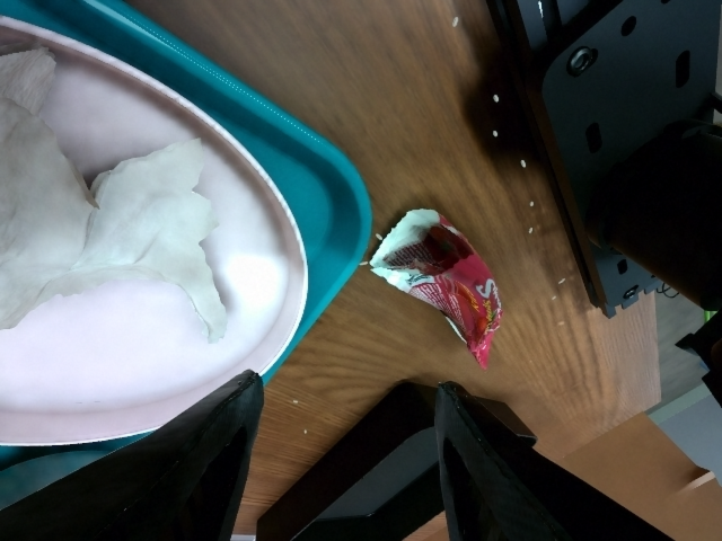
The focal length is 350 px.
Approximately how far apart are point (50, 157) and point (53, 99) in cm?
2.9

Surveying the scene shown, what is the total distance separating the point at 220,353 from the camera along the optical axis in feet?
0.644

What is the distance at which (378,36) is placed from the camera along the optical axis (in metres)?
0.134

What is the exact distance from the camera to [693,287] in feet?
0.475

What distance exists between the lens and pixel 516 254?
0.236m

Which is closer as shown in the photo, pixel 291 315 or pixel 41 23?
pixel 41 23

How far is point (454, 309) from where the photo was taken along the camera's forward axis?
0.729 ft

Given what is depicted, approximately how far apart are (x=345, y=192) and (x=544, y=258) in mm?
169

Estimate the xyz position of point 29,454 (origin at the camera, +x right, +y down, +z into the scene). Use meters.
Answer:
(-0.193, 0.108, 0.205)

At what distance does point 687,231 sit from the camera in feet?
0.461

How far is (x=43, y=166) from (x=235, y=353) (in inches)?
5.02

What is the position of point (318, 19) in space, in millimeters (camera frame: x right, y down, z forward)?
(-15, -89, 125)

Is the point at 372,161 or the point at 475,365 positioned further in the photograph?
the point at 475,365

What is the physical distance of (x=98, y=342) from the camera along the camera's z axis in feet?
0.553

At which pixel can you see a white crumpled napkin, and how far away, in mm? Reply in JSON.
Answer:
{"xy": [125, 203], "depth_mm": 120}

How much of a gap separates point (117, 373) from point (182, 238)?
9.6 centimetres

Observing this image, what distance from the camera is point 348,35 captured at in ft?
0.428

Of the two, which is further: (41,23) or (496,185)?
(496,185)

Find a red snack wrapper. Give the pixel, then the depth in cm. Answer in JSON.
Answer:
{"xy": [410, 259], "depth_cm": 20.7}
